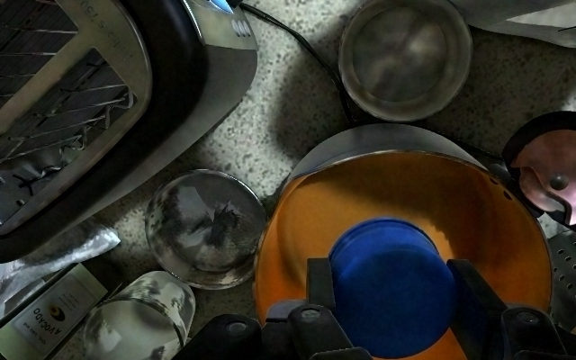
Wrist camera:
### Measure the straight-line distance from the small metal bowl at pixel <405, 81> to the shallow round dish at pixel <196, 220>. In centimetres, please. Roughly is fine. Tell me briefly.
Roughly 25 cm.

### Measure the straight-line distance from the black power cord at pixel <342, 100> to the spot at <567, 276>. In centimetres, please. Roughly is fine. Tell me briefly.
Roughly 25 cm.

### Measure the straight-line distance from the spot at <274, 3> to the spot at <61, 313>. In centimetres, please. Roughly is fine. Tell me briefly.
Roughly 35 cm.

### Measure the straight-line distance from the spot at <39, 262> to the spot at <283, 103>. In centimetres, please. Roughly is fine. Tell me briefly.
Roughly 30 cm.

### Measure the straight-line distance from the spot at <136, 198> to the spot at <328, 343>. In centimetres, please. Roughly is fine. Tell me briefly.
Roughly 44 cm.

### Distance of the black power cord at pixel <342, 100> from the lens, in centimetres? Roughly is fine. Tell me briefly.
Around 43 cm.

### please estimate depth for the shallow round dish at pixel <196, 220>
In centimetres, please. Roughly is fine. Answer in a sentence.
I'd say 51 cm.

### Estimate depth: the small metal bowl at pixel <405, 81>. In centimetres, please. Roughly is fine. Answer in a sentence.
The depth is 45 cm.

